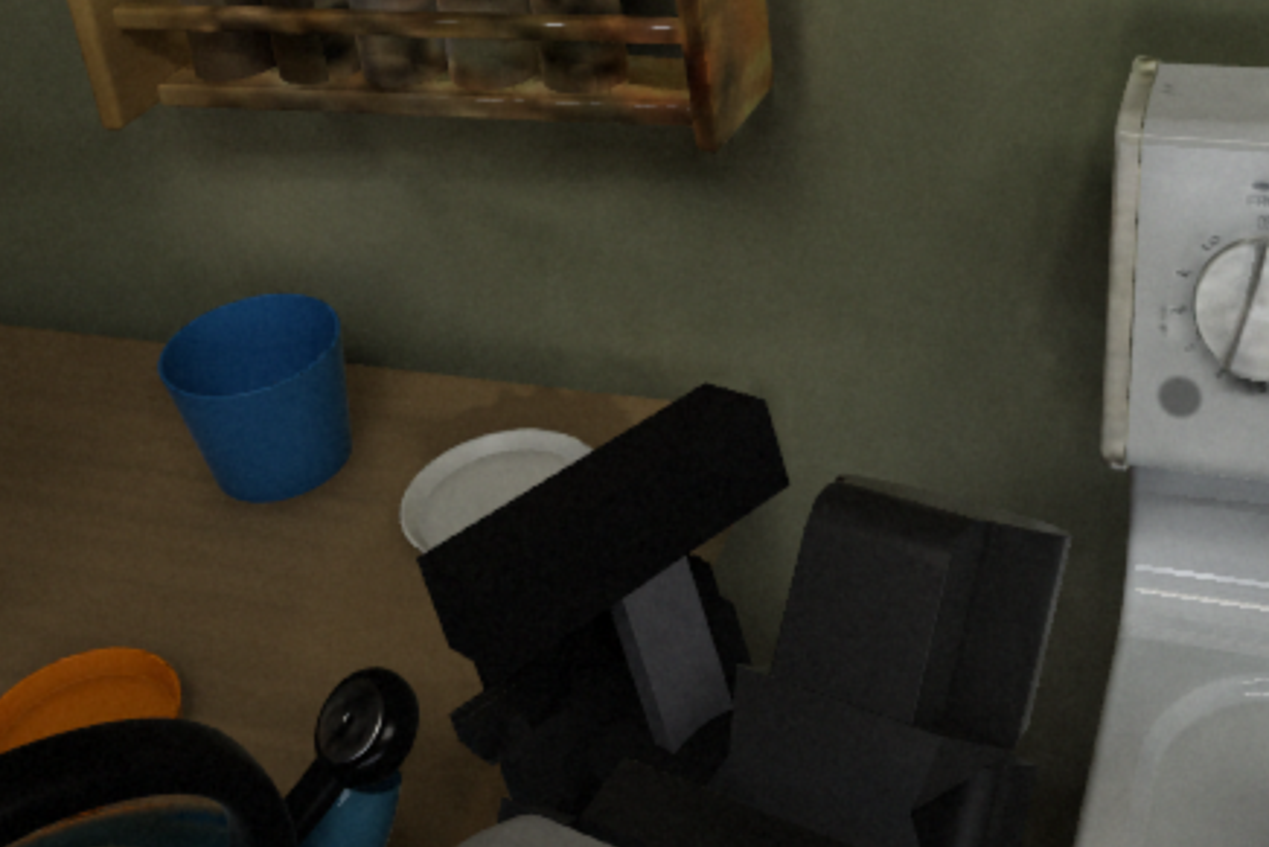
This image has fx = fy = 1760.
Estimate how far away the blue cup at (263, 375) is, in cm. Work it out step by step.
Physical size ~ 11.0 cm
Endpoints: (227, 303), (318, 485)
Size in pixels = sqrt((318 - 227)**2 + (485 - 303)**2) = 203 px
Depth = focal length * physical size / size in pixels = 1760 * 11.0 / 203 = 95.4 cm
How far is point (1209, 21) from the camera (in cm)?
75.7
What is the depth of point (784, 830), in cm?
34.7
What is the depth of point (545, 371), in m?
0.980
